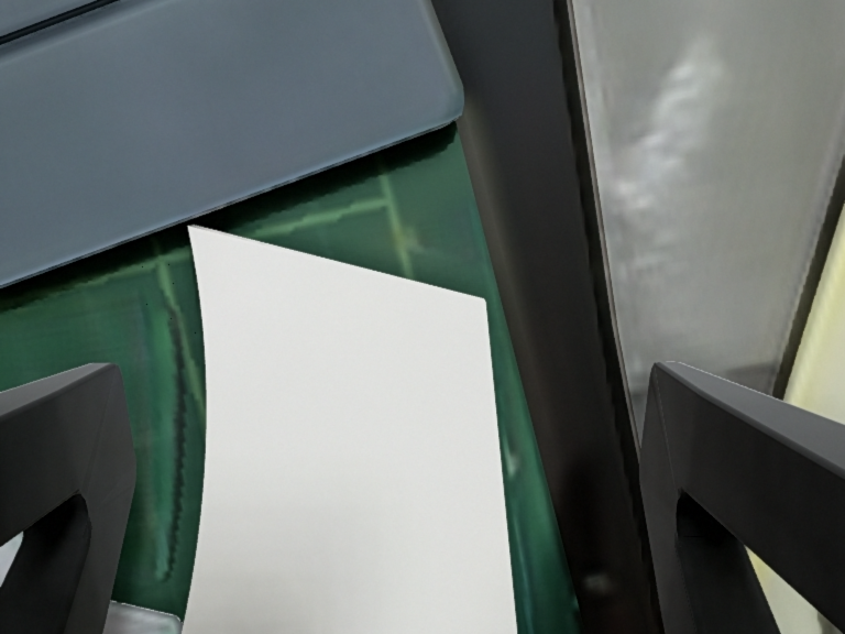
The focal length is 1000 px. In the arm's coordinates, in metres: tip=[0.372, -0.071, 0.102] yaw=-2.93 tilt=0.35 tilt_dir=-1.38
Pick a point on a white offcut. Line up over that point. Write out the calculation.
White offcut: at (368, 510)
Spot straight below the gripper: (390, 391)
Gap right in the picture ≈ -0.002 m
Gap up in the picture ≈ -0.015 m
Picture right, in the arm's axes = (cos(yaw), sin(yaw)) = (cos(-2.93), sin(-2.93)) = (-0.978, -0.210)
Picture up, in the arm's axes = (-sin(yaw), cos(yaw)) = (0.210, -0.978)
Move = gap right · picture right + gap up · picture up = -0.002 · (-0.978, -0.210) + (-0.015) · (0.210, -0.978) = (-0.001, 0.015) m
Goal = tip + move = (0.372, -0.071) + (-0.001, 0.015) = (0.371, -0.056) m
Distance to move = √((-0.001)² + 0.015²) = 0.015 m
Lined up before the move (within 0.02 m)? 0.015 < 0.02, so yes
